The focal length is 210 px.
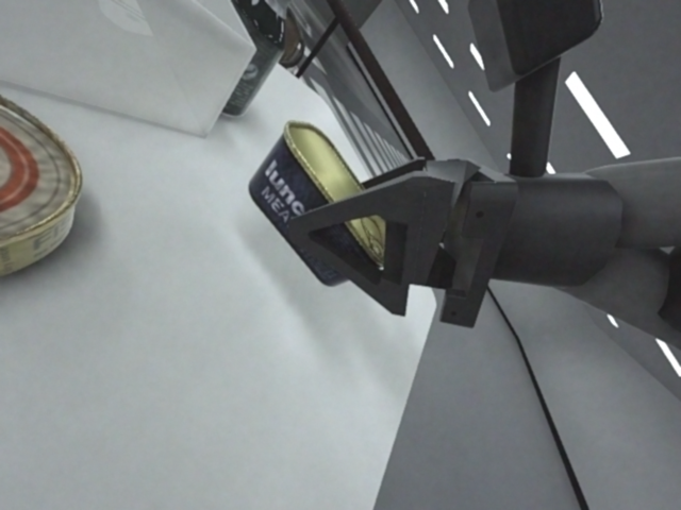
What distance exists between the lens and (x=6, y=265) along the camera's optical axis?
3.14 inches

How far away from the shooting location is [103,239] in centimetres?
11.2

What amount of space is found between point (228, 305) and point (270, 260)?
0.055 meters

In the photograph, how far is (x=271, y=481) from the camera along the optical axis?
119 mm

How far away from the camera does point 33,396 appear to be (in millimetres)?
78

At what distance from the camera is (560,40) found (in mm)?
69

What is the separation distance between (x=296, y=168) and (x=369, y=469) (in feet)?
0.749

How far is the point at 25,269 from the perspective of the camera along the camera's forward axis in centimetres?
8.9

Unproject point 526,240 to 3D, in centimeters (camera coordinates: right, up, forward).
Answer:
(8.0, 0.6, 9.2)

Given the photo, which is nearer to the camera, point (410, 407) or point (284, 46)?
point (284, 46)

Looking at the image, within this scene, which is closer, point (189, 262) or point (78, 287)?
point (78, 287)

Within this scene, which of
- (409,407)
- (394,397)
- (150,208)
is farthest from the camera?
(409,407)

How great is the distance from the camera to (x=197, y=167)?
174 mm

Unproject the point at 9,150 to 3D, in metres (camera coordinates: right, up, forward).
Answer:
(-0.126, 0.040, 0.081)

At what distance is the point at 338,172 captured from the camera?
14.4 cm

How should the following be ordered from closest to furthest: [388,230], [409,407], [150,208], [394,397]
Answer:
[388,230] → [150,208] → [394,397] → [409,407]

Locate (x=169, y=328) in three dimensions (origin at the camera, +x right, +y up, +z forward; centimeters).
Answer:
(-9.3, -4.0, 11.6)

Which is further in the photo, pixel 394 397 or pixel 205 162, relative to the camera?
pixel 394 397

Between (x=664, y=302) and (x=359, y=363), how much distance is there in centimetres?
19.2

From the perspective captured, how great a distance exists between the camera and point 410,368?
11.10 inches

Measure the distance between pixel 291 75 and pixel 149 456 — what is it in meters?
0.579

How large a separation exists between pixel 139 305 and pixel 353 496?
0.188 metres

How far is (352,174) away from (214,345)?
144mm
